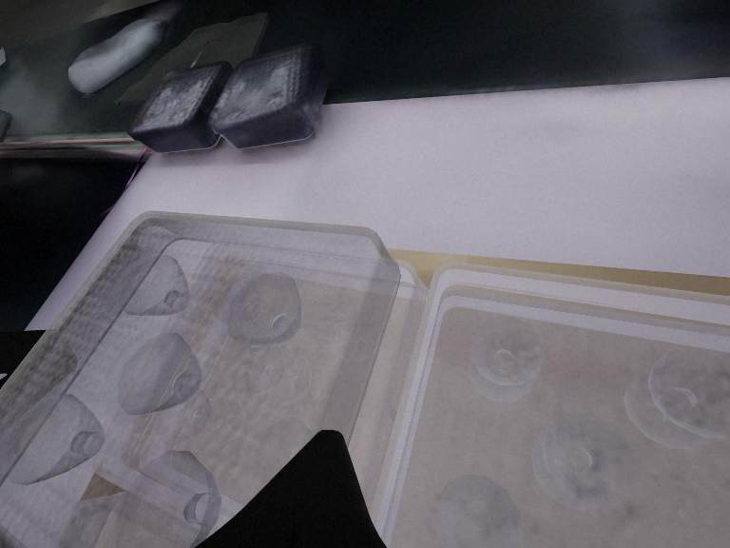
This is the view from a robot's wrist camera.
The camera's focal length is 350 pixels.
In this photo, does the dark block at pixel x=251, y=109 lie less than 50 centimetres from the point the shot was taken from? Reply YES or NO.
YES.

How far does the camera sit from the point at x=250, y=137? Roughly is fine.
35 centimetres.

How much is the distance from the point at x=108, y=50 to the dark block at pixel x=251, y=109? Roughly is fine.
55 centimetres.

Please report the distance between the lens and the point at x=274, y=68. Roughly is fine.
36 centimetres.

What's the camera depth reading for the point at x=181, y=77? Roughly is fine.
43 centimetres.

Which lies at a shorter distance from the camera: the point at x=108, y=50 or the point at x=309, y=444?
The point at x=309, y=444.

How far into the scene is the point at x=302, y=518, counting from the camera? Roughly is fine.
4 centimetres.

